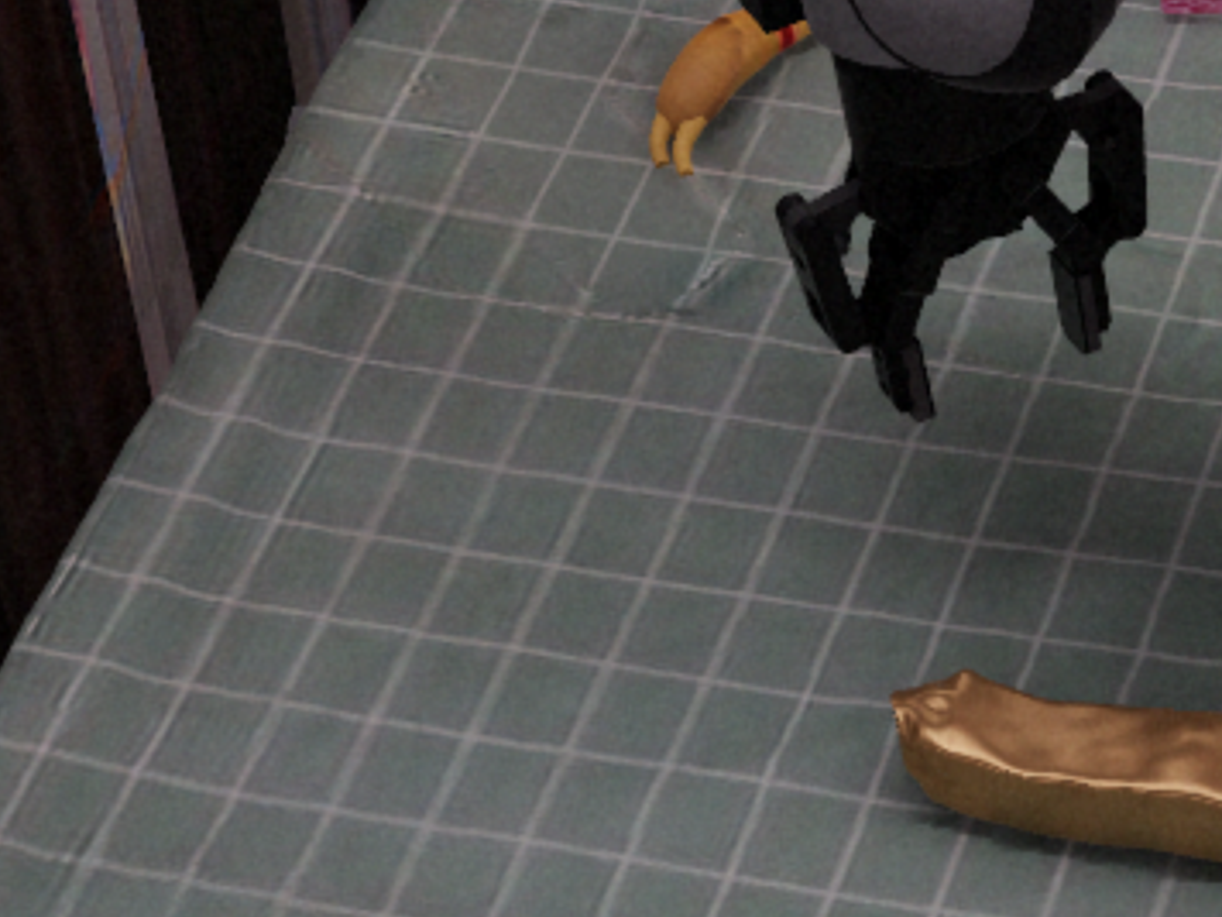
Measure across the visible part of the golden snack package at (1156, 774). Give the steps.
True size ≈ 5.0 cm
Edges: (1145, 847), (1168, 707)
Apparent size = √((1168 - 1145)² + (847 - 707)²) = 142 px
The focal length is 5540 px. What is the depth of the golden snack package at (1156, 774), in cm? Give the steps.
Distance = focal length · true size / apparent size = 5540 · 5.0 / 142 = 195.1 cm
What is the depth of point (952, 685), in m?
1.979
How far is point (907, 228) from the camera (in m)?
1.985
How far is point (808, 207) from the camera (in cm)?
197.8
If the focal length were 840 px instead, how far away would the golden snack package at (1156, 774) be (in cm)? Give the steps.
Distance = focal length · true size / apparent size = 840 · 5.0 / 142 = 29.6 cm
